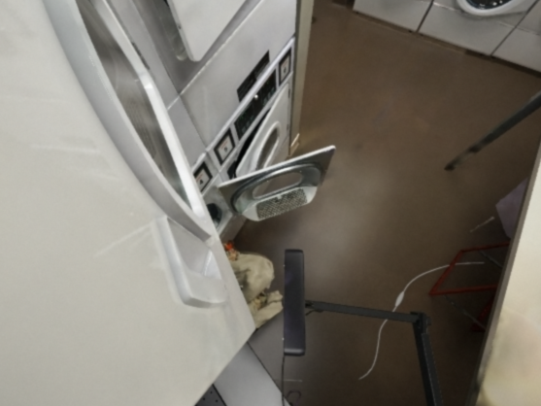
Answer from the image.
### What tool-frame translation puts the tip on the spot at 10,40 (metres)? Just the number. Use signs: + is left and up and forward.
(+0.100, +0.136, +0.051)

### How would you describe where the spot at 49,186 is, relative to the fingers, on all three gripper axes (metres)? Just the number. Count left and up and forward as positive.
(+0.069, +0.082, +0.015)

